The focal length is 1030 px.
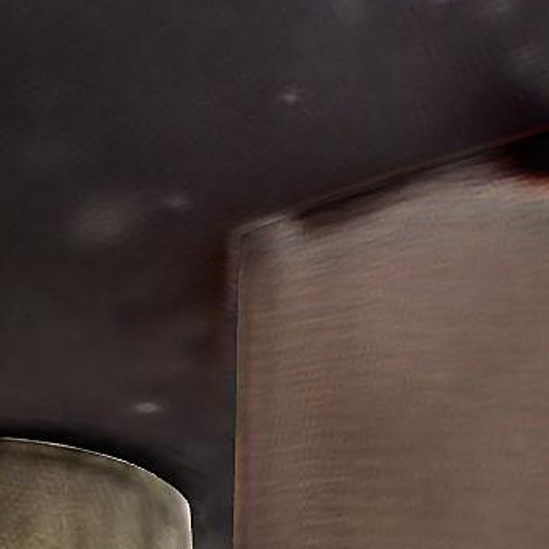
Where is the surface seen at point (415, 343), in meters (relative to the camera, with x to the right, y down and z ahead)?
(0.038, 0.019, 0.277)

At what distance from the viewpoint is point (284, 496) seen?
273 millimetres

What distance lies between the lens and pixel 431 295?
28.3 cm

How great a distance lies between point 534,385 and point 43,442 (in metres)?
0.245

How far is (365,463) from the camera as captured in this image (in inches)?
10.46

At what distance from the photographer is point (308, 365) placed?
0.949ft

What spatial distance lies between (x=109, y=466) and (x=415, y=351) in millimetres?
204

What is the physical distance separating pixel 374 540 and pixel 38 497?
0.201 meters

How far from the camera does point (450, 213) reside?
295mm

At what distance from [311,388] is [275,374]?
0.044ft

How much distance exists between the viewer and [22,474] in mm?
417

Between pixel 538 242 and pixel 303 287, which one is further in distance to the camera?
pixel 303 287

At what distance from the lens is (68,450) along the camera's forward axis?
1.412 feet

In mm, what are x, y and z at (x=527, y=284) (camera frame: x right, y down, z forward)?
(67, 3, 271)

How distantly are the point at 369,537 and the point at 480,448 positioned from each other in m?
0.035

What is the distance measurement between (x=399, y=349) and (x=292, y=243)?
0.178 ft

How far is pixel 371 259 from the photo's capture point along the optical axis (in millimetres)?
298

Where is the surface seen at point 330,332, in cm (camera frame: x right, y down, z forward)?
(1.6, 1.6, 29.1)

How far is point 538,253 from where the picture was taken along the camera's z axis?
275mm
